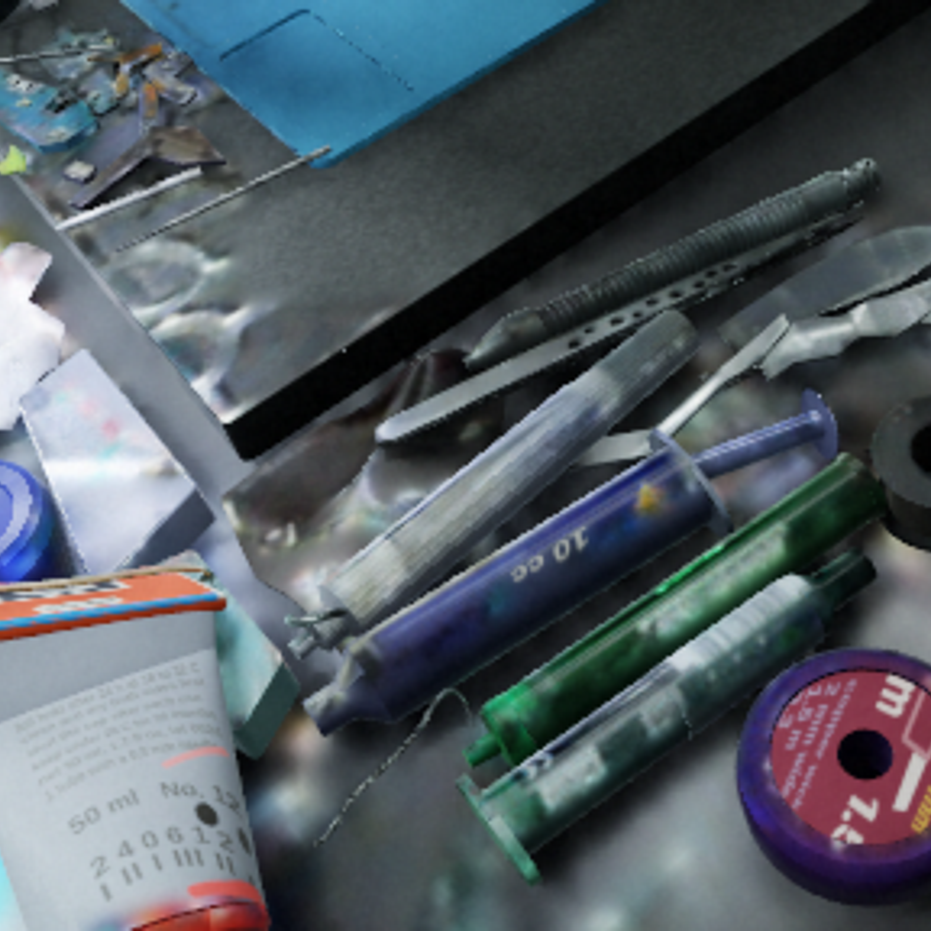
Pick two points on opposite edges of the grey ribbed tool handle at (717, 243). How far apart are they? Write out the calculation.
True size ≈ 12.0 cm
Endpoints: (462, 359), (878, 171)
Size in pixels = √((878 - 462)² + (359 - 171)²) = 457 px
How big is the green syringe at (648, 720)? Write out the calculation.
True size ≈ 9.3 cm
Endpoints: (505, 824), (870, 559)
Size in pixels = √((870 - 505)² + (824 - 559)²) = 451 px
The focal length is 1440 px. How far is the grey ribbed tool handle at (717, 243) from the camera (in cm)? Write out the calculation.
Distance = focal length · true size / size in pixels = 1440 · 12.0 / 457 = 37.8 cm
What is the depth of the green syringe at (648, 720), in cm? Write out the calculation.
Distance = focal length · true size / size in pixels = 1440 · 9.3 / 451 = 29.7 cm
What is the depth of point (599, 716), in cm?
28.7
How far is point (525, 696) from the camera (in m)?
0.290
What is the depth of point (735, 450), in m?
0.323
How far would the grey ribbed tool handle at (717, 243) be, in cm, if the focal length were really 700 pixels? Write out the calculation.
Distance = focal length · true size / size in pixels = 700 · 12.0 / 457 = 18.4 cm
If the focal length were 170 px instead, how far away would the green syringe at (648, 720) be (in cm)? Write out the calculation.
Distance = focal length · true size / size in pixels = 170 · 9.3 / 451 = 3.5 cm
